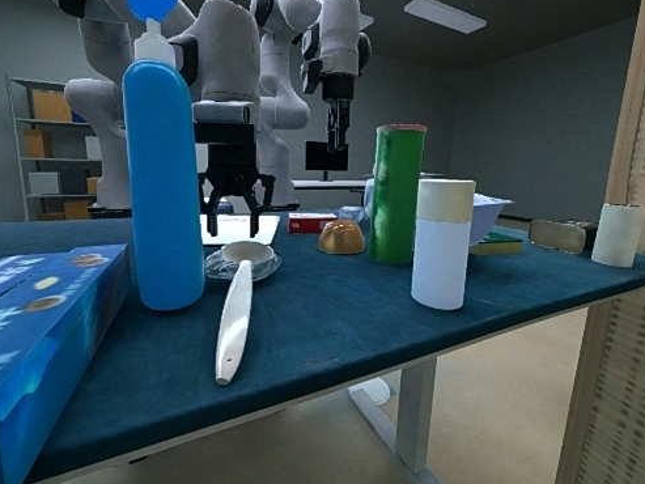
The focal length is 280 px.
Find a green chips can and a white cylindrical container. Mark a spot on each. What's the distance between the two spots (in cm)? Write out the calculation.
Green chips can: at (400, 153), depth ≈ 39.5 cm
White cylindrical container: at (442, 289), depth ≈ 28.3 cm
Gap across the image ≈ 16.2 cm
Depth gap = 39.5 − 28.3 = 11.2 cm
Distance = √(gap across the image² + depth gap²) = √(16.2² + 11.2²) = 19.7 cm
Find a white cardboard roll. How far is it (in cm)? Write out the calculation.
Location: (615, 217)
Edges: (610, 265), (625, 204)
Apparent size = √((625 − 610)² + (265 − 204)²) = 63 px
Real size ≈ 9.8 cm
Distance = focal length × real size ÷ apparent size = 280 × 9.8 ÷ 63 = 43.6 cm
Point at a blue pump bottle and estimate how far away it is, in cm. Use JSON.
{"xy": [162, 246], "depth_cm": 25.6}
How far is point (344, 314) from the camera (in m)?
0.27
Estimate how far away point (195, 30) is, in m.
0.40
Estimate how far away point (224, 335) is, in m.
0.21
